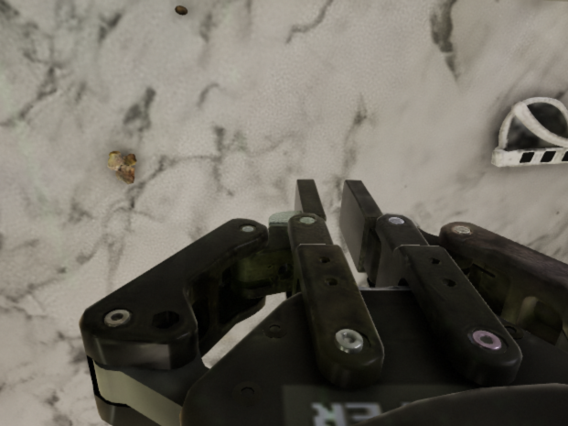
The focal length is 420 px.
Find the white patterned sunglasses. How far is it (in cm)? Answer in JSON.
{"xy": [532, 143], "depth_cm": 26.6}
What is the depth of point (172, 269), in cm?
10.1
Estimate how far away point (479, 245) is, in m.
0.118
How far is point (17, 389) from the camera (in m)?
0.324
